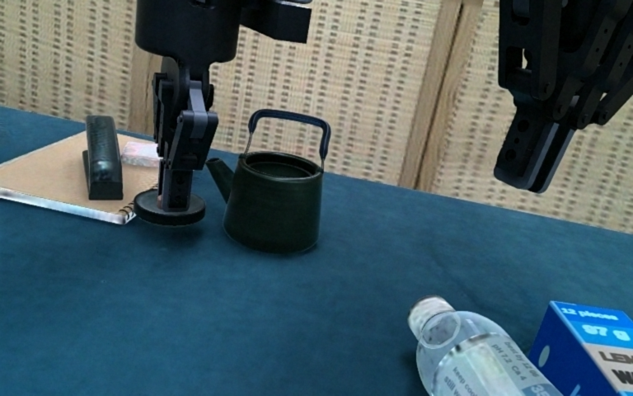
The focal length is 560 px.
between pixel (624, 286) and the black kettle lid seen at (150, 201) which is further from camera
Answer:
pixel (624, 286)
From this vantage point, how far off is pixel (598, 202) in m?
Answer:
approximately 0.92 metres
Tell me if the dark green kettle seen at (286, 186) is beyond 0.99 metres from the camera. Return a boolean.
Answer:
false
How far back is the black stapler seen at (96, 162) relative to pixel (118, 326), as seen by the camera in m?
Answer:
approximately 0.14 metres
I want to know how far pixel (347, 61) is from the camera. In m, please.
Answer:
approximately 0.88 metres
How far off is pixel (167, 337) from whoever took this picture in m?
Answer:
approximately 0.35 metres
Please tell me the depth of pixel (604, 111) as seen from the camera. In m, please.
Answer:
approximately 0.30 metres
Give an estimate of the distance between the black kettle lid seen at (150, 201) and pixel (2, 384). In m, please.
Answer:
approximately 0.20 metres
